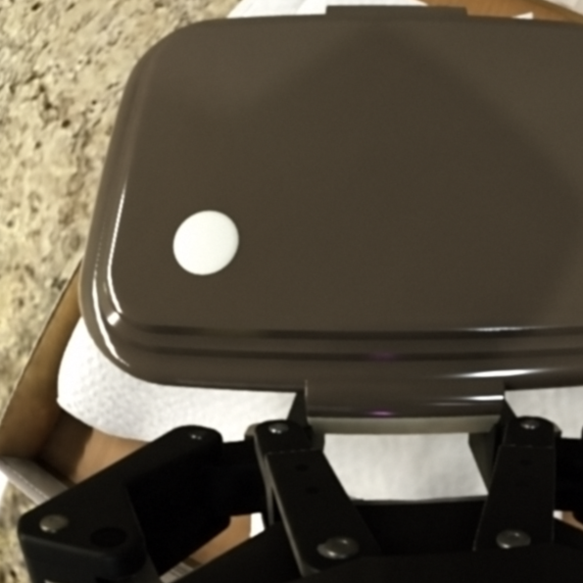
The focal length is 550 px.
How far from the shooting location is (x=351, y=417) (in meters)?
0.14

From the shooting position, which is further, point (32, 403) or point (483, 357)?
point (32, 403)

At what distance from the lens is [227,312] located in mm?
132

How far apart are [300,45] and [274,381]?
9.7cm

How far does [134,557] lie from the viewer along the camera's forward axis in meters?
0.08

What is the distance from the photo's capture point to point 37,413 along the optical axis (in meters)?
0.26

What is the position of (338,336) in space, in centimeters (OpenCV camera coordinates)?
(1.1, 1.1, 13.0)

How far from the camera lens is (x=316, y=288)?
0.13 metres

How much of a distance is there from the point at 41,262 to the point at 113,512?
0.25m

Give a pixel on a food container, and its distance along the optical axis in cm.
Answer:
(481, 159), 13.4 cm

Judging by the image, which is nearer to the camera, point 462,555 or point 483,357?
point 462,555

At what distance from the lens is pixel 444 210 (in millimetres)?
132

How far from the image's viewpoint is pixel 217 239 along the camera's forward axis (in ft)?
0.45

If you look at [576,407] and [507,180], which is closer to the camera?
[507,180]

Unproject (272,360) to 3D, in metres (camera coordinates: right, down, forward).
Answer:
(-0.005, 0.017, 0.136)

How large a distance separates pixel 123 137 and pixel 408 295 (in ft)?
0.32

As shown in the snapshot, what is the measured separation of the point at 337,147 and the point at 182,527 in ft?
0.33

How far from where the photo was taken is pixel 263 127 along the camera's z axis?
0.15 metres
